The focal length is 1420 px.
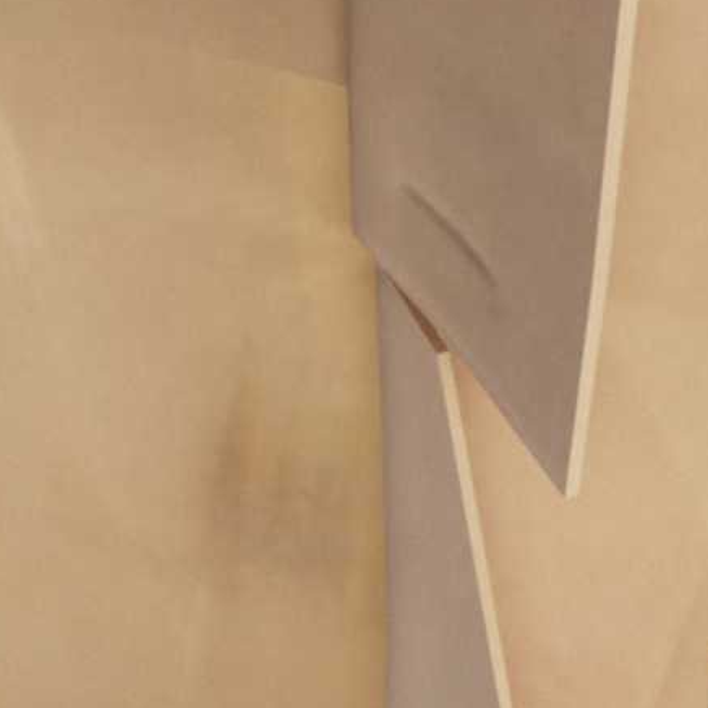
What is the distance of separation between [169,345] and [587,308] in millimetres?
102

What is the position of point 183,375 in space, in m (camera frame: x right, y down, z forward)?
(-0.028, 0.003, 0.237)

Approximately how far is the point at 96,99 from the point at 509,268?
7.5 centimetres

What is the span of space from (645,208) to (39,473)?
129mm

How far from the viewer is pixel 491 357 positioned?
0.578ft

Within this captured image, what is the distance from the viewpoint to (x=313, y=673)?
0.281m

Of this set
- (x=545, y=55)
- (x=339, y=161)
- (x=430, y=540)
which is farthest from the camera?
(x=430, y=540)

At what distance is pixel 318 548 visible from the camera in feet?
0.841

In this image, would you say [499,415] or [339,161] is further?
[499,415]

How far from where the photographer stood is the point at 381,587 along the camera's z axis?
0.259m

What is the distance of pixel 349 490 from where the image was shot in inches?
9.62

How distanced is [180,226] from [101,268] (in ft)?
0.060

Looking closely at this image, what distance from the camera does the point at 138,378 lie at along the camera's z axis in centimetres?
24.1

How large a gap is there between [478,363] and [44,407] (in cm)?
10.1

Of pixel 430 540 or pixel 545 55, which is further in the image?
pixel 430 540

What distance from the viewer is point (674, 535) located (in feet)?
0.756

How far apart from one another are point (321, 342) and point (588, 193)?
3.54 inches

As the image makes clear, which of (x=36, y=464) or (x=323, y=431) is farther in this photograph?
(x=36, y=464)

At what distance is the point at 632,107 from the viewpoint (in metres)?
0.182

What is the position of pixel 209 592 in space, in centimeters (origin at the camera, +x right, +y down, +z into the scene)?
(-2.8, 4.5, 27.4)

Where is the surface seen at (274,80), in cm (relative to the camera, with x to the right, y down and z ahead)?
(-1.1, -3.8, 19.4)

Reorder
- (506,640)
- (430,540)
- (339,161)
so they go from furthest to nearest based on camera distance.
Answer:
(506,640)
(430,540)
(339,161)

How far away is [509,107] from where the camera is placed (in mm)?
151
